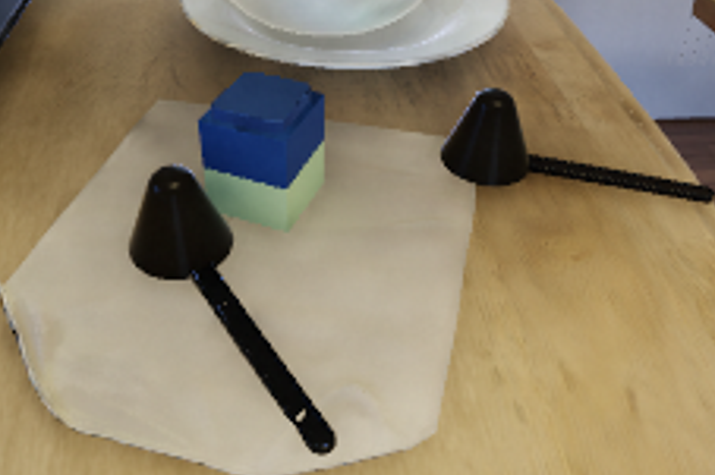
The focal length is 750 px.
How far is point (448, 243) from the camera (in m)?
0.25
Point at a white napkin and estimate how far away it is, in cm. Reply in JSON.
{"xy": [354, 344], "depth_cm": 21.6}
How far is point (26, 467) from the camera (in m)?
0.19
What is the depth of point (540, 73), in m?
0.34
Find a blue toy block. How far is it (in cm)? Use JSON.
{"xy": [275, 111], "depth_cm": 23.8}
